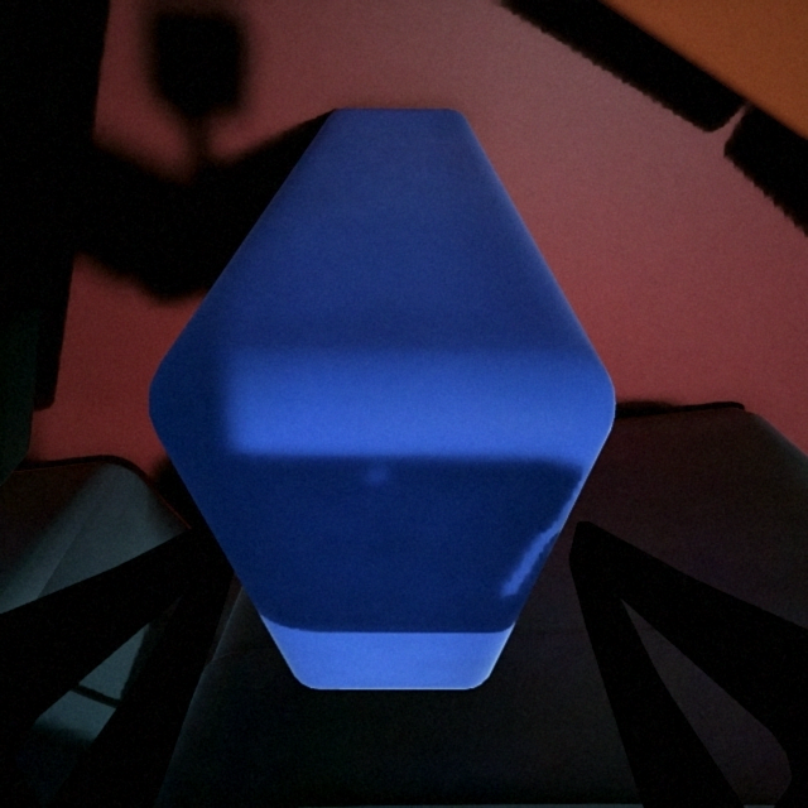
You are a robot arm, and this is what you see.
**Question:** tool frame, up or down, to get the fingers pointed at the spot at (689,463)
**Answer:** down

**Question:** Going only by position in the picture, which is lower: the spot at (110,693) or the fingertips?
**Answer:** the spot at (110,693)

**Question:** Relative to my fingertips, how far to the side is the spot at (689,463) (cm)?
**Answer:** right by 21.0

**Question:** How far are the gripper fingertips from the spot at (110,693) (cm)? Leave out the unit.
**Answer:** 37.2

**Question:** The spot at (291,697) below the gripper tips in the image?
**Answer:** yes

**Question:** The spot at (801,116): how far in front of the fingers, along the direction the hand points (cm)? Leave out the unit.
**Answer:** 12.1

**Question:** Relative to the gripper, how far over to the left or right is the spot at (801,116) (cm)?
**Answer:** right by 16.4

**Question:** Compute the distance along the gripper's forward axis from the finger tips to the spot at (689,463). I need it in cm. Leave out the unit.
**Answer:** 18.2

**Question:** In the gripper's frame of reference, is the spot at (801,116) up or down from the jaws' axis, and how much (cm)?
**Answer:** up by 11.5

